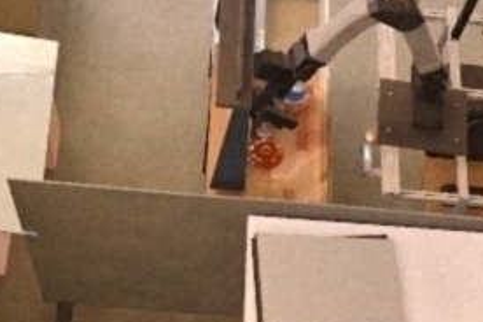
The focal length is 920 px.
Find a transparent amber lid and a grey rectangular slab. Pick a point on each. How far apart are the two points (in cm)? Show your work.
Transparent amber lid: pixel (270, 158), depth ≈ 222.0 cm
Grey rectangular slab: pixel (296, 289), depth ≈ 192.1 cm
Offset across the image ≈ 31.9 cm
Depth offset = 222.0 - 192.1 = 29.9 cm
Distance = sqrt(offset across the image^2 + depth offset^2) = sqrt(31.9^2 + 29.9^2) = 43.7 cm
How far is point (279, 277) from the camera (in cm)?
192.6
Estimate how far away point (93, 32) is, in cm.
294.4
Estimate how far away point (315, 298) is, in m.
1.920
